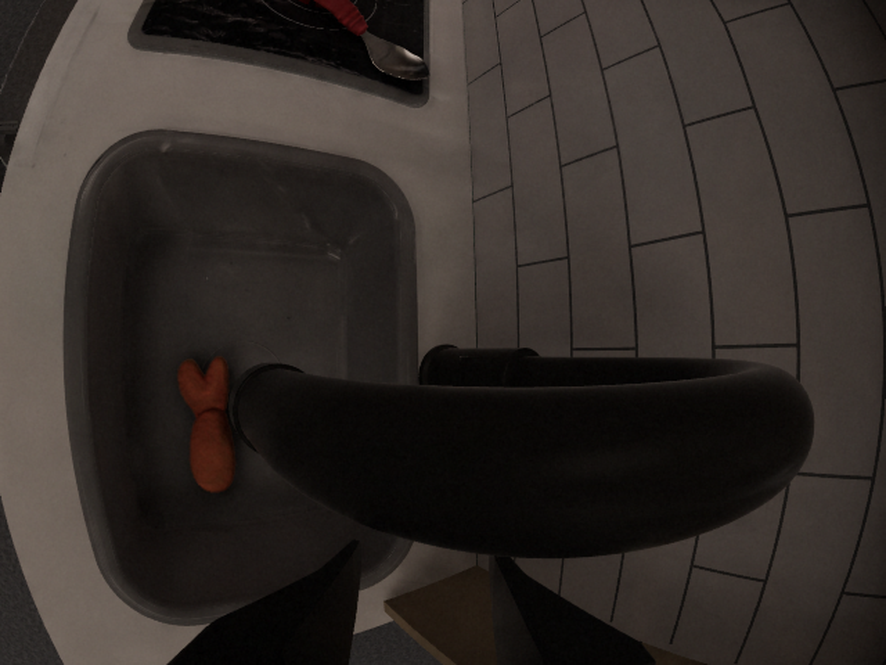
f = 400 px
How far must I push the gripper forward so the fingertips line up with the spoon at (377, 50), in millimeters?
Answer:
48 millimeters.
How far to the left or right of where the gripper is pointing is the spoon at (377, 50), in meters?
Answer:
0.036 meters left.
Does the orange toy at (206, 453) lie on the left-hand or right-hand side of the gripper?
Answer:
Left.
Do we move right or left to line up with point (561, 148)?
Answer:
Right.
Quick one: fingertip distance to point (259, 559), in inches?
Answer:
5.0 inches.
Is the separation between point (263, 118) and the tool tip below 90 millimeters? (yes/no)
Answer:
No.
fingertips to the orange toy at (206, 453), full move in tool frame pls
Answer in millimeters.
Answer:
124 millimeters left, 21 millimeters up and 58 millimeters forward.
